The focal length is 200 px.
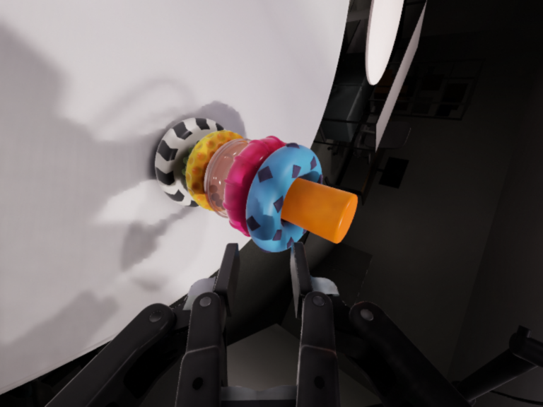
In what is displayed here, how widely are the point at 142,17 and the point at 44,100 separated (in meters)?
0.102

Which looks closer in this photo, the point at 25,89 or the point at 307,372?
the point at 307,372

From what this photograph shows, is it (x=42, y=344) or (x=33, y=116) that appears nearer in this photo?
(x=33, y=116)

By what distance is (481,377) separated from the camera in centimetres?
35.2

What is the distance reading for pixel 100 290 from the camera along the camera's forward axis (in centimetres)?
20.8

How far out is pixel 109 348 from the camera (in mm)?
72

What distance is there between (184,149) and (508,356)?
0.526 metres

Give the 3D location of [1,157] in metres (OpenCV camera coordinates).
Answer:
(-0.177, -0.030, 0.134)

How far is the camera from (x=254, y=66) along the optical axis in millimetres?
286

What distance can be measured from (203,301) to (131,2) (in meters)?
0.231

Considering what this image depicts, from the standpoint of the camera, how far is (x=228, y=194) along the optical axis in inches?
6.29

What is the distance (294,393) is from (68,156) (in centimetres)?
21.4

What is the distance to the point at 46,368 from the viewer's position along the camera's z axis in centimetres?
19.0

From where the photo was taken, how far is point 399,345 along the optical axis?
0.072m

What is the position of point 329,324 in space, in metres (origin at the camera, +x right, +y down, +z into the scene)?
(0.022, 0.046, 0.079)

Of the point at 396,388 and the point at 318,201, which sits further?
the point at 318,201

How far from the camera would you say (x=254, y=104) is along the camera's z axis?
30.8cm
